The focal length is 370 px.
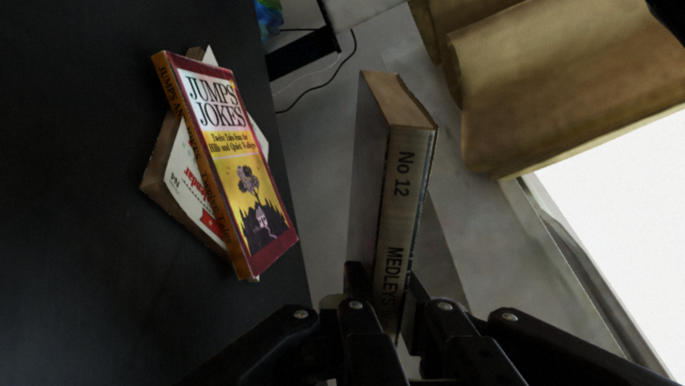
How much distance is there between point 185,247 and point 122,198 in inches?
2.29

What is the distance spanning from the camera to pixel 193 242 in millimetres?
268

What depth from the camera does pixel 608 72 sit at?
0.586 m

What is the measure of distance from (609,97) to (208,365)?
69.4 cm

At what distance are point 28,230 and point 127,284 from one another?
5.8 centimetres

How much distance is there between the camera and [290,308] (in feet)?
0.386

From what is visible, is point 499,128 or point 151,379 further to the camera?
point 499,128

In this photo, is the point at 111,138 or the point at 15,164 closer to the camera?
the point at 15,164

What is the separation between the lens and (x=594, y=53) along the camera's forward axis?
1.867 feet

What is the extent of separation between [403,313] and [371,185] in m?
0.050

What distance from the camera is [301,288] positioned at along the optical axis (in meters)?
0.427

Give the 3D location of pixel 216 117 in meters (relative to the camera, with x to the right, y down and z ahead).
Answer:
(-0.109, -0.064, 0.313)

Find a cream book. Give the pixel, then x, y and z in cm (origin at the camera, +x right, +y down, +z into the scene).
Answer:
(411,145), at (2.0, -1.4, 11.3)

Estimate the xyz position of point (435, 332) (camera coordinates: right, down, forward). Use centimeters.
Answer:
(2.7, 4.1, 11.3)

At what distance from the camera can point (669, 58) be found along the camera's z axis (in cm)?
57.2

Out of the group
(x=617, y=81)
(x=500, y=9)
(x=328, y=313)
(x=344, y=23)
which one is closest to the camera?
(x=328, y=313)

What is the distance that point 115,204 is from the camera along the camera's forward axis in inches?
8.29

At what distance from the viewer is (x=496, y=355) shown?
0.094m
